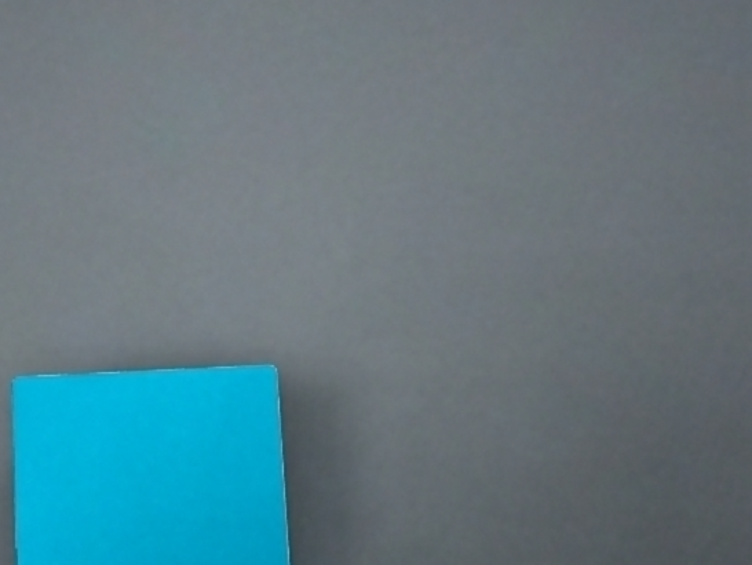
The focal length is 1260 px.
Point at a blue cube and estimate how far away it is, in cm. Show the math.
Location: (117, 498)
Endpoints: (15, 512), (284, 497)
Size in the image = √((284 − 15)² + (512 − 497)²) = 269 px
Actual size ≈ 3.9 cm
Depth = focal length × actual size ÷ size in the image = 1260 × 3.9 ÷ 269 = 18.3 cm
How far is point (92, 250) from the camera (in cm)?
23.2
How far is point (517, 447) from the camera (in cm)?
22.9
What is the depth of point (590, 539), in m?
0.226
